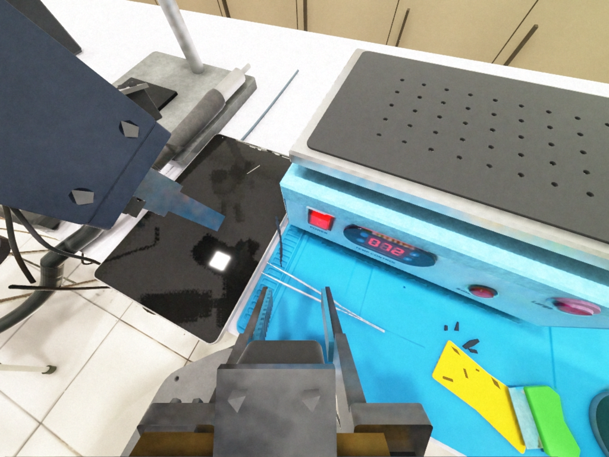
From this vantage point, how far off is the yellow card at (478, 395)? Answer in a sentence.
The distance from the camera to the yellow card at (478, 395) comes out to 16.2 cm.
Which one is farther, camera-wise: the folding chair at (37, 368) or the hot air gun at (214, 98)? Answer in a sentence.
As for the folding chair at (37, 368) and the hot air gun at (214, 98), the farther away is the folding chair.
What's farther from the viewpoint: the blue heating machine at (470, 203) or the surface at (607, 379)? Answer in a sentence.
Between the blue heating machine at (470, 203) and the surface at (607, 379), the greater distance from the camera belongs to the surface at (607, 379).
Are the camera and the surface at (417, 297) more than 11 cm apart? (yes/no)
yes
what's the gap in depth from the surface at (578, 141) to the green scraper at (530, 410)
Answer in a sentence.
How much farther the green scraper at (530, 410) is than the surface at (578, 141) from the camera: 2.6 cm.
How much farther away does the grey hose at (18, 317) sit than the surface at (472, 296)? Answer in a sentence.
The front-to-back separation from the surface at (472, 296) back to the grey hose at (18, 317) is 6.6 cm.
